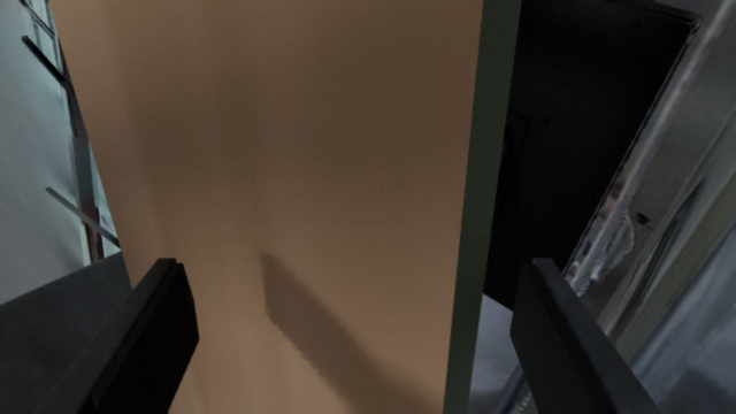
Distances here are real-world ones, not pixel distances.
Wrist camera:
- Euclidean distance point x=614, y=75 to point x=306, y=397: 26.0 inches.
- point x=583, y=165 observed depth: 28.5 inches.
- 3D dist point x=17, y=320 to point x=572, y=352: 15.3 inches.
